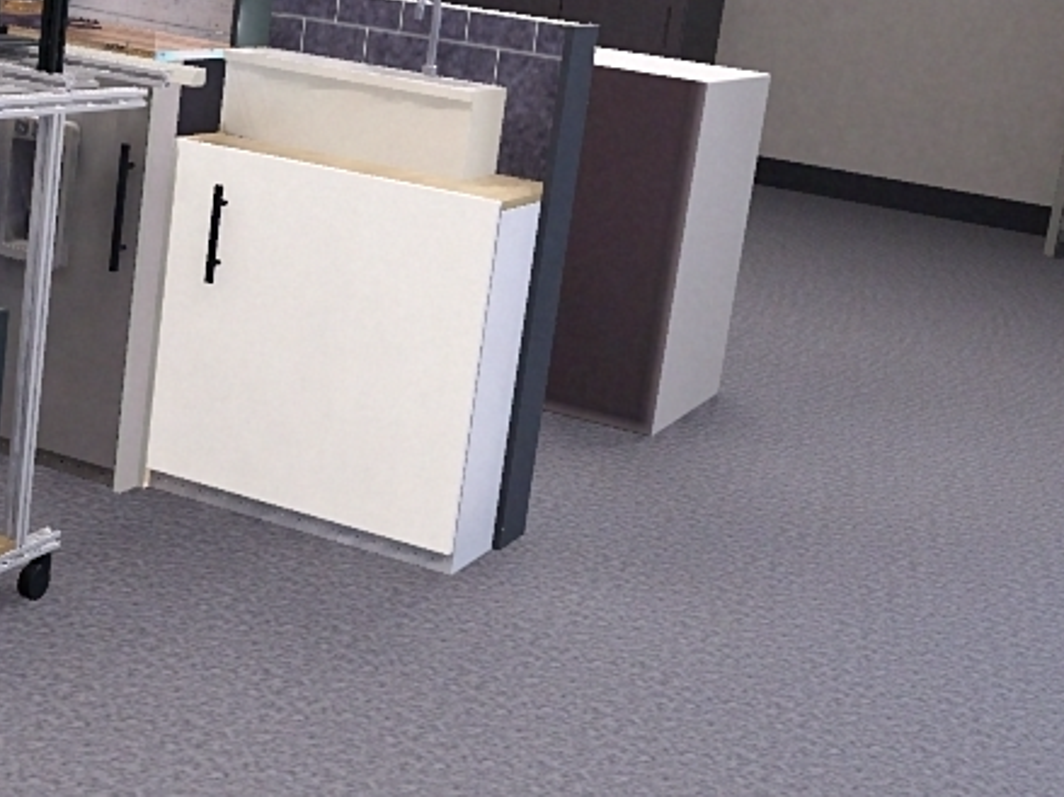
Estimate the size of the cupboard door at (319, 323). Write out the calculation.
True size ~ 45.6 cm
Edges: (293, 511), (341, 169)
Size in the image = sqrt((341 - 293)**2 + (511 - 169)**2) = 345 px
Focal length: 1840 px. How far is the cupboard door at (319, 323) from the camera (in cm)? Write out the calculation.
Distance = focal length * true size / size in the image = 1840 * 45.6 / 345 = 243.2 cm
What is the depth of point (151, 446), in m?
2.507
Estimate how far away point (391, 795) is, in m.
1.746
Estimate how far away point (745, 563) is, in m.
2.522
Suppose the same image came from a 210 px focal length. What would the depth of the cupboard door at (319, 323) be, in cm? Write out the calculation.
Distance = focal length * true size / size in the image = 210 * 45.6 / 345 = 27.8 cm
